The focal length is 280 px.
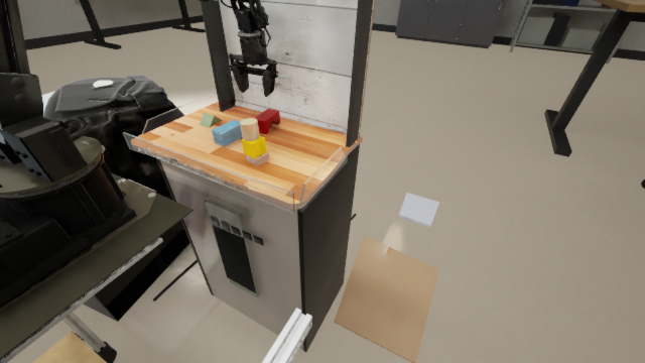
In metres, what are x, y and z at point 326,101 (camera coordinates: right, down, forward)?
(0.007, -0.165, 0.576)

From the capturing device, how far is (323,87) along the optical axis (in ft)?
1.845

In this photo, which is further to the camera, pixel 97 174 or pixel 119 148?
pixel 119 148

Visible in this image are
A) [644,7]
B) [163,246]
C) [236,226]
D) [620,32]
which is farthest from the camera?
[620,32]

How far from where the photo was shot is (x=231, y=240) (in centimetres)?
57.8

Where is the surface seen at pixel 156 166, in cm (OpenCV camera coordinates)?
(-46.7, -4.1, 78.6)

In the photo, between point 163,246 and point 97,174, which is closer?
point 97,174

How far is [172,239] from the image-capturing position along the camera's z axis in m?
0.944

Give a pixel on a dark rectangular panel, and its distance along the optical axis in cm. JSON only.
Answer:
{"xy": [231, 256], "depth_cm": 62.1}

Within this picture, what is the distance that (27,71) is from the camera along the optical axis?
10.01 inches

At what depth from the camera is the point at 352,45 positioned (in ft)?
1.602

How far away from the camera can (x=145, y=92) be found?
2.330 feet

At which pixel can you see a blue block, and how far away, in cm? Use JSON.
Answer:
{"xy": [228, 135], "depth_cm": 54.0}

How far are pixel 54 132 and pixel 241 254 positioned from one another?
1.319ft

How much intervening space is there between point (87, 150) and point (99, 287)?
16.0 centimetres

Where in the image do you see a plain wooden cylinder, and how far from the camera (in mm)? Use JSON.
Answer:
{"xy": [251, 130], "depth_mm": 463}

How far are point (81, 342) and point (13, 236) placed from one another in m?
0.513

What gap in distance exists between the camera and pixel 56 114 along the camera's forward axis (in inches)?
27.01

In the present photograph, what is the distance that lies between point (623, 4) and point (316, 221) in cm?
171.4

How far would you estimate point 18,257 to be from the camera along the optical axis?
0.257 metres
